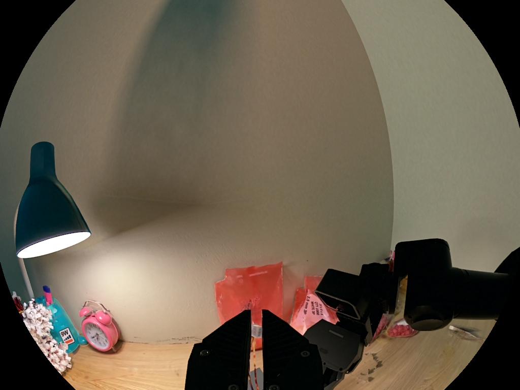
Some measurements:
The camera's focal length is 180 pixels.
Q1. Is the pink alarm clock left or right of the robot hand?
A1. left

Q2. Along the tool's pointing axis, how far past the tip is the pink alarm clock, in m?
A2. approximately 0.097 meters

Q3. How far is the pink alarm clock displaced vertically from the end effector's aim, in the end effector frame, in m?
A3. 0.153 meters down

